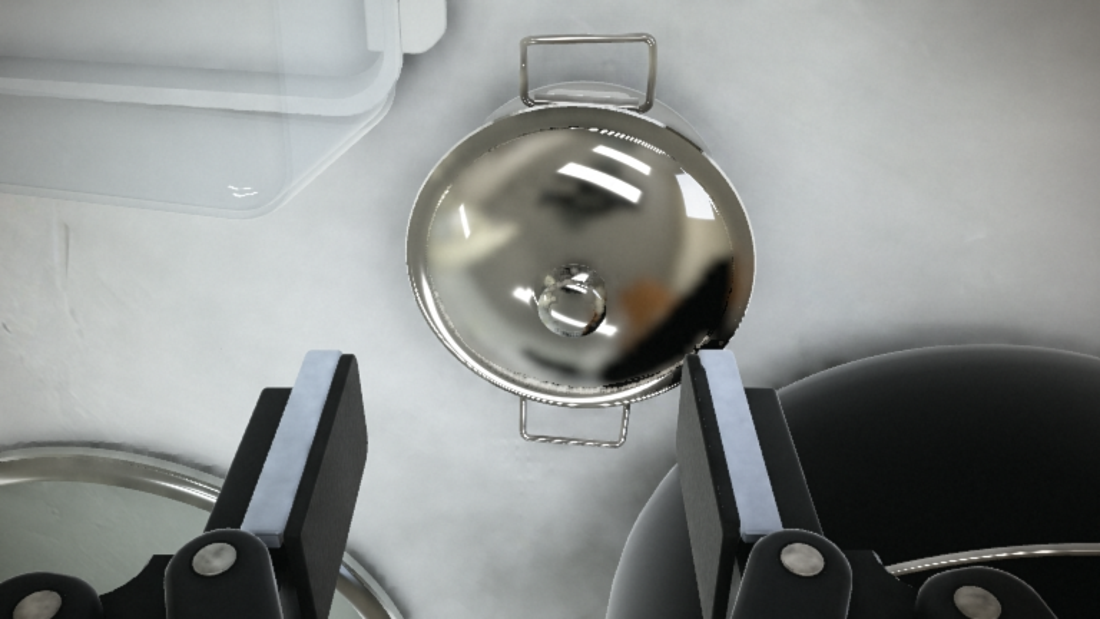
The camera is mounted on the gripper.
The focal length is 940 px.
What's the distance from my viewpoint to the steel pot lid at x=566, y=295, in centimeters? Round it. 24
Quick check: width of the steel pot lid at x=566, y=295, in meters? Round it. 0.10
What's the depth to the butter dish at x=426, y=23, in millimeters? 251
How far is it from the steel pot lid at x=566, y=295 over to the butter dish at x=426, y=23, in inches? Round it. 3
